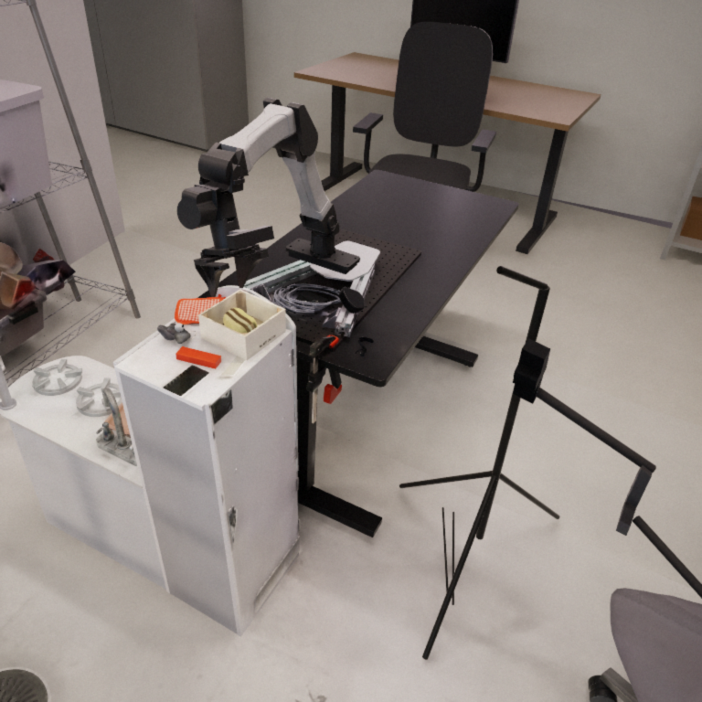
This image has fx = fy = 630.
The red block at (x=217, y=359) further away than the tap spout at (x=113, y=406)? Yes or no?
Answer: no
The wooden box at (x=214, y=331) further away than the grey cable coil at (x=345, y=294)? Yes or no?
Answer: no
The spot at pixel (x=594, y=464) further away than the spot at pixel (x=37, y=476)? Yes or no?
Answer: yes
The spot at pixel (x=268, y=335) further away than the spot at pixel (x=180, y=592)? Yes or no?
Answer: no
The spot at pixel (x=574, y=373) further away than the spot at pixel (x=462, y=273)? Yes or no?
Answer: yes
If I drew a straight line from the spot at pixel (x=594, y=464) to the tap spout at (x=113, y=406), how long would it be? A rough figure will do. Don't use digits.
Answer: one hundred sixty-five centimetres
